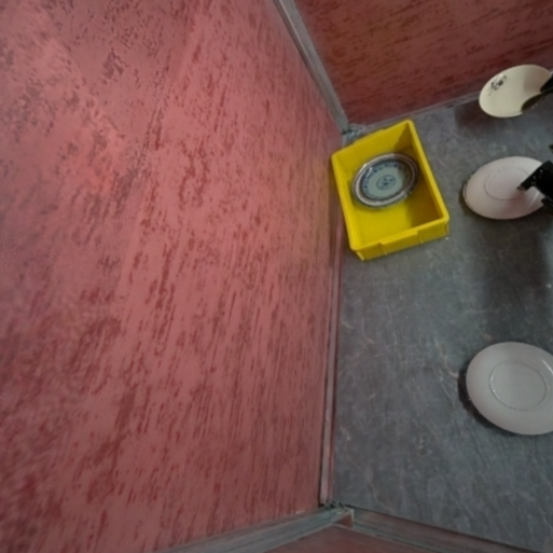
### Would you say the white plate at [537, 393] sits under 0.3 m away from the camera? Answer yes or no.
No.

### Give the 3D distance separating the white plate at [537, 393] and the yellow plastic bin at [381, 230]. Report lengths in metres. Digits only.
0.532

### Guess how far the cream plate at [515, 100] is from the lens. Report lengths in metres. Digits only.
0.953

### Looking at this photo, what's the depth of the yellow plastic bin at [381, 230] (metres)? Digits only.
1.066

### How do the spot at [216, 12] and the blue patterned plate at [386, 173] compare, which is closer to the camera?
spot at [216, 12]

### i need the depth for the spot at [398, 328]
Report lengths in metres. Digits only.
0.942

